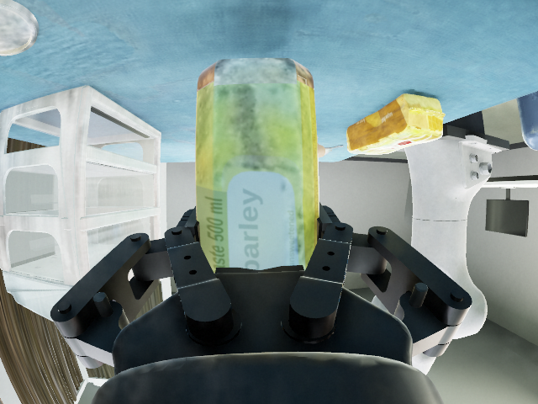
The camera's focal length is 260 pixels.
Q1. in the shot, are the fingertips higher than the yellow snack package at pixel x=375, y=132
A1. no

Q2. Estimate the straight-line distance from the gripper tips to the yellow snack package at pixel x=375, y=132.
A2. 22.7 cm

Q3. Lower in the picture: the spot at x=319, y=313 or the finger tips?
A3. the spot at x=319, y=313

